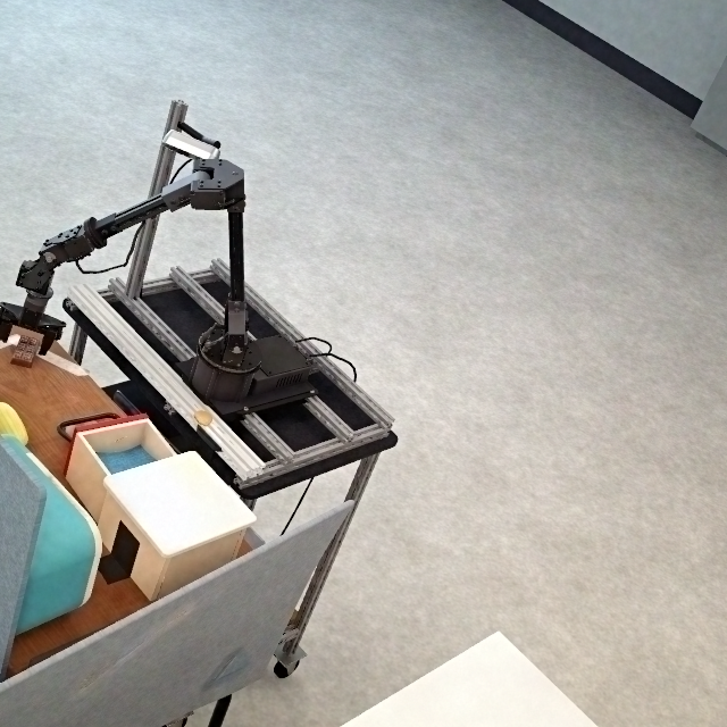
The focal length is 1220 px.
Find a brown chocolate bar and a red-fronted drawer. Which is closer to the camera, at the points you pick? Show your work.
Brown chocolate bar: at (27, 356), depth ≈ 184.8 cm
Red-fronted drawer: at (84, 481), depth ≈ 164.2 cm
Compare the depths: 164.2 < 184.8
Answer: red-fronted drawer
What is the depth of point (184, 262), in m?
3.486
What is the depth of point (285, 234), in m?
3.804
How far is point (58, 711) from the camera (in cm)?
141.1
